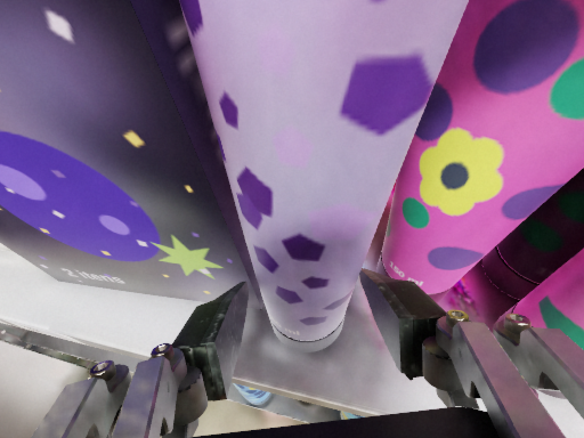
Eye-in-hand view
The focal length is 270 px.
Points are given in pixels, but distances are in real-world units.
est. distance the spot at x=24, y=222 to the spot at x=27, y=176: 5.0 cm
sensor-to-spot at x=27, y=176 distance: 11.8 cm
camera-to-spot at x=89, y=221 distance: 13.7 cm
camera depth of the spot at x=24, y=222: 14.9 cm
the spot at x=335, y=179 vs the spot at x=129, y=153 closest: the spot at x=335, y=179
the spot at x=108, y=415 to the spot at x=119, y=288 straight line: 16.5 cm
